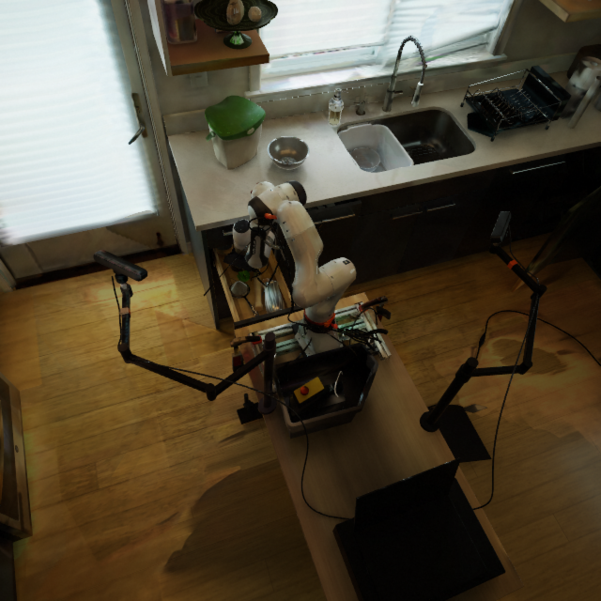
From this vantage point, how far off is the dish rack located at (541, 89)?
=> ~8.7 feet
I'd like to know the distance between the compost bin located at (229, 136) and the soap dispenser located at (339, 103).
=> ~2.2 feet
Check whether the compost bin located at (229, 136) lies at a greater depth than the soap dispenser located at (339, 103). Answer yes or no.
=> no
If I drew a straight line from pixel (201, 362) to the dish rack located at (541, 89), how long would it be?
=> ~7.8 feet
camera to pixel (186, 452) longer than camera to pixel (146, 35)? Answer yes or no.
=> yes
Based on this photo, what's the distance between pixel (146, 35) and pixel (37, 312)?
=> ~5.6 feet
What's the camera's distance to pixel (515, 449)?
=> ~8.5 feet
